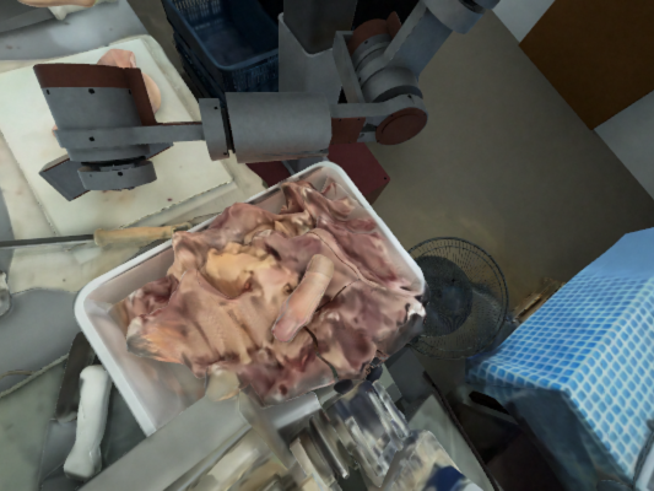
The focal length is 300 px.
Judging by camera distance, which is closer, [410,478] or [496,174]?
[410,478]

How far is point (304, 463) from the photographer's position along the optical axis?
0.318 m

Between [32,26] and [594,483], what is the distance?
1748mm

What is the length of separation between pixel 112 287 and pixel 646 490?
1.188 metres

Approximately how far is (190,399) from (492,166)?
200.3 cm

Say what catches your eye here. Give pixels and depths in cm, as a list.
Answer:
- sharpening steel (167,232): 51.8 cm
- black round fan (450,312): 93.7 cm

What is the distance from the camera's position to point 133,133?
29.2 cm

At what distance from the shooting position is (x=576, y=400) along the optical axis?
722mm

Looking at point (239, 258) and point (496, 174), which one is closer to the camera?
point (239, 258)

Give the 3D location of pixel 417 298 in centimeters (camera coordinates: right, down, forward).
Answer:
(13.3, 7.7, 42.2)

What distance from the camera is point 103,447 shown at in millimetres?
404

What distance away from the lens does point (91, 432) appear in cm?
38.4

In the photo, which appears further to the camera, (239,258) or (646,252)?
(646,252)

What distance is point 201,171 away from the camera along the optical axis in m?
0.577

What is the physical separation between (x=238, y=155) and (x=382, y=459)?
1.180ft

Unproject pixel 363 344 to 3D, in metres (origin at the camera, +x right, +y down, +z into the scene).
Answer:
(0.050, 0.129, 0.387)

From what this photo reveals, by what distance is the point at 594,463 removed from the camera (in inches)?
29.90

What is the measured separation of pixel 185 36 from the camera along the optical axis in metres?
1.326
